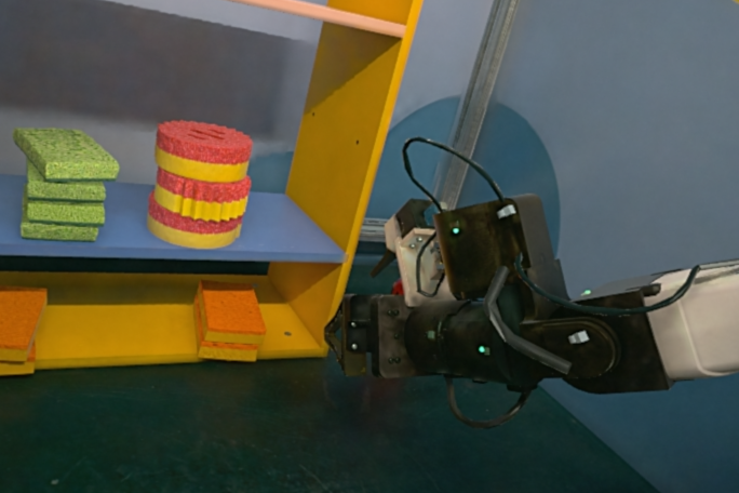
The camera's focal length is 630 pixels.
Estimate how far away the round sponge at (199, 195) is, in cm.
65.7
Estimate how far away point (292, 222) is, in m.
0.805
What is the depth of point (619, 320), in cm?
36.5
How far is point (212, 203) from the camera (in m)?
0.647
